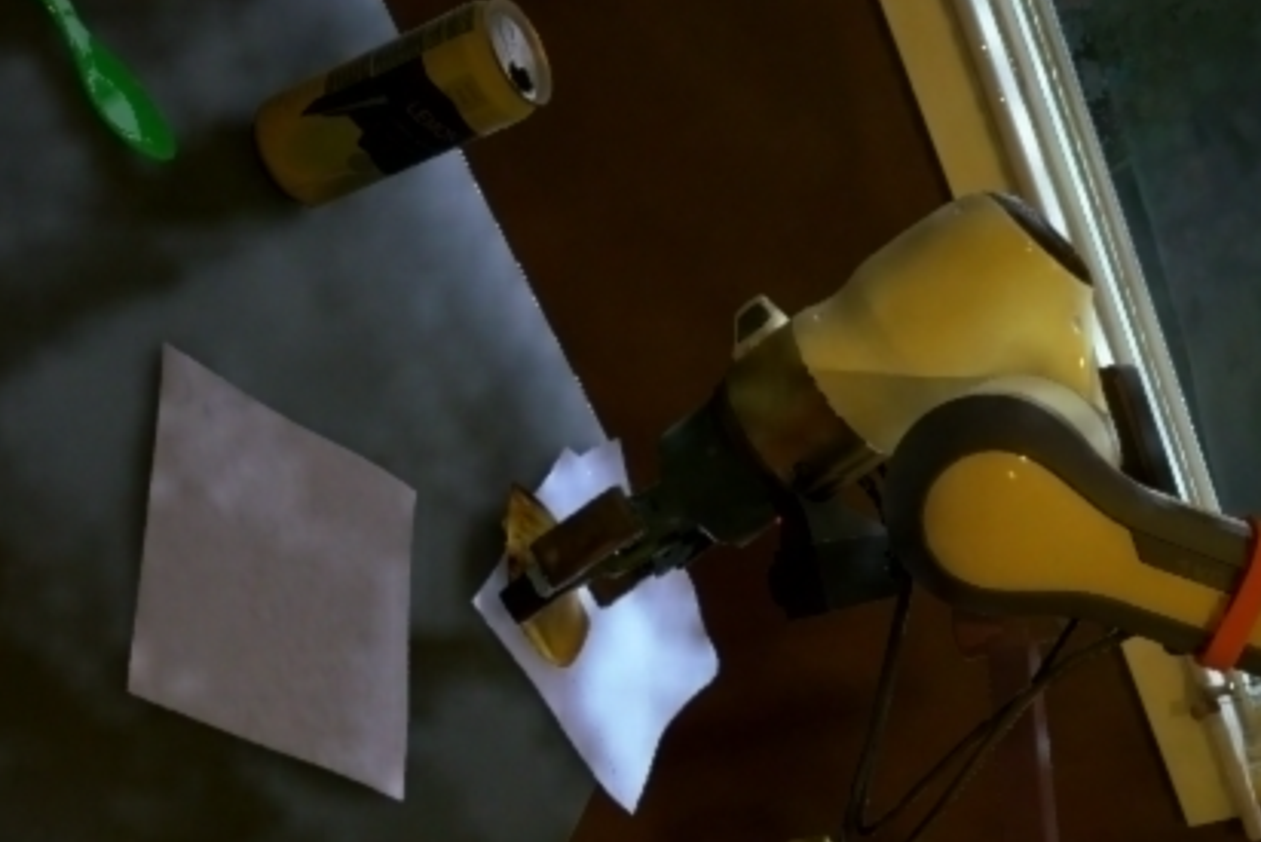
Please tell me the depth of the flat napkin as seen from the camera. (Unit: inches) A rough figure will do.
26
Along whichever side is longest, how long is the yellow drink can? (Unit: inches) A rough figure will do.
6
